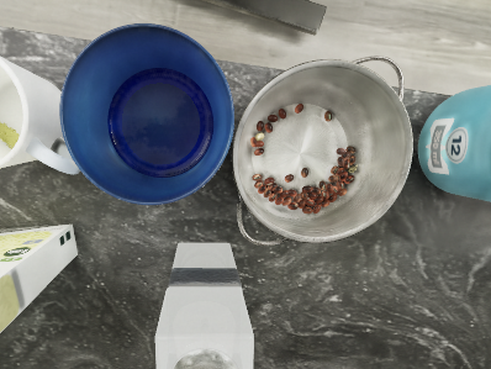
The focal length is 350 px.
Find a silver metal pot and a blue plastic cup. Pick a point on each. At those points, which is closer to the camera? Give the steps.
Silver metal pot: pixel (371, 109), depth ~ 25.7 cm
Blue plastic cup: pixel (144, 115), depth ~ 22.2 cm
Compare the depths: 22.2 < 25.7
Closer to the camera: blue plastic cup
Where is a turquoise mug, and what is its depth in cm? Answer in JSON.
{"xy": [460, 140], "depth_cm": 23.2}
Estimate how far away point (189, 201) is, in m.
0.30
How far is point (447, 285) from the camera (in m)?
0.32
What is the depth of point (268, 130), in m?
0.28
